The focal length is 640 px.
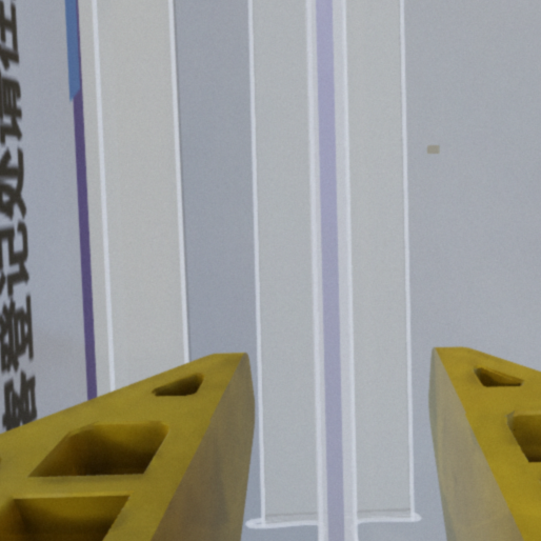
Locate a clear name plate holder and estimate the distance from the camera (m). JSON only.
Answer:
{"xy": [363, 471], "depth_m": 0.187}

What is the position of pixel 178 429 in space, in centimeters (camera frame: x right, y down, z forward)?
(-0.9, 1.7, 7.5)

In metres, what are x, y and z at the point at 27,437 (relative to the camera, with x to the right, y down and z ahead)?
(-0.025, 0.017, 0.076)

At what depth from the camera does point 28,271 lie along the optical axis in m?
0.139

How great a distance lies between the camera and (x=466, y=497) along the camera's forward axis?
74 mm

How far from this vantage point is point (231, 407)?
3.41 inches

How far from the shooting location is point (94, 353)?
0.574 ft

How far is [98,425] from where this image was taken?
78 millimetres

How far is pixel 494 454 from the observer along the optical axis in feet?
0.211

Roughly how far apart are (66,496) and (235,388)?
0.028 m

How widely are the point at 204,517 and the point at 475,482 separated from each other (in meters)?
0.029

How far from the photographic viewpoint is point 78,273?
0.539 feet

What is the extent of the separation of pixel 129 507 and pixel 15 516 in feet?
0.039

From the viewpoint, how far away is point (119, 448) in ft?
0.262

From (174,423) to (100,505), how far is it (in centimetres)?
1.2
